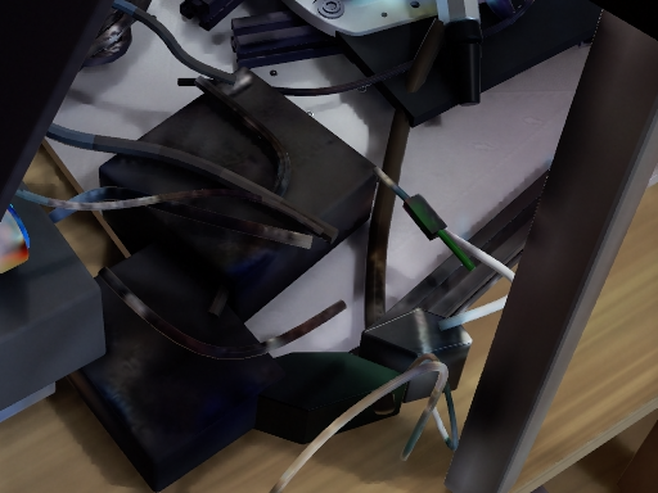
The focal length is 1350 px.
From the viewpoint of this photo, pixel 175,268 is 73.1 centimeters away.
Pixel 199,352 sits 66.4 centimeters from the camera.
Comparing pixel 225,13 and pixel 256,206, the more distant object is pixel 225,13.
